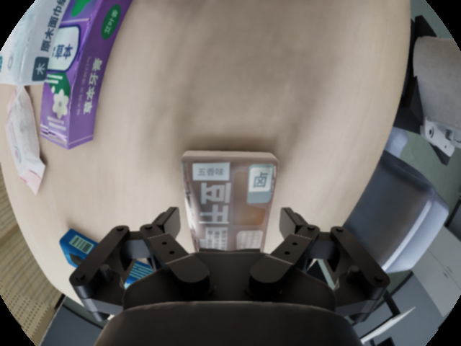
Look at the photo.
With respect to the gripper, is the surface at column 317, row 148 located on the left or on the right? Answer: Right.
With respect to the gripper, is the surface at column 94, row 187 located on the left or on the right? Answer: Left.
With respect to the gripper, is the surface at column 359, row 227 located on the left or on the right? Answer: Right.
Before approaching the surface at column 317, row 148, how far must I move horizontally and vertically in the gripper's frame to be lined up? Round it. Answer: 9 centimeters to the right and 6 centimeters up.
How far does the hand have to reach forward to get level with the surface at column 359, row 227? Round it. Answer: 15 centimeters.
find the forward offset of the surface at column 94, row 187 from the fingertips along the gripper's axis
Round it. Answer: 3 centimeters.
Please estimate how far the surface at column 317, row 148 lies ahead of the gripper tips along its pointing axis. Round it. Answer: 2 centimeters.
